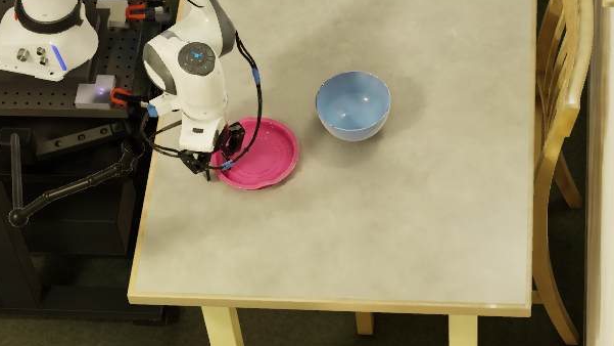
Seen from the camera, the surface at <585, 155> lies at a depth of 4.31 m.
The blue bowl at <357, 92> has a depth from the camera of 3.48 m.
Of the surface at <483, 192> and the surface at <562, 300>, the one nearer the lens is the surface at <483, 192>.
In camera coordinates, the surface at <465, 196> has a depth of 3.35 m.
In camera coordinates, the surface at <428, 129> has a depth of 3.45 m.
